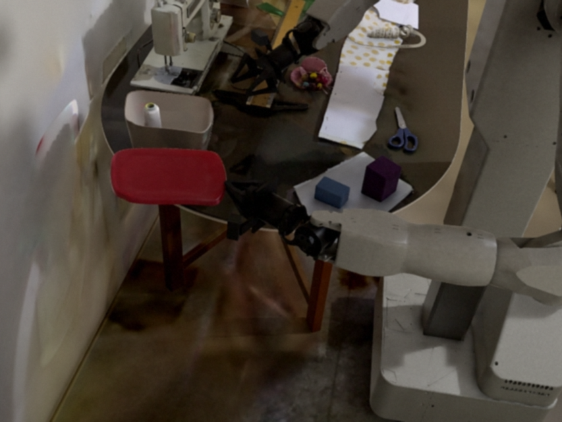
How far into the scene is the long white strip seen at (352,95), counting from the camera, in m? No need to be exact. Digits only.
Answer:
1.9
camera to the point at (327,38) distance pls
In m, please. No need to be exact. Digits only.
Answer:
1.6
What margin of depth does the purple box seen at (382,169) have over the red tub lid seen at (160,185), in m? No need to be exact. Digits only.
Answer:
0.2
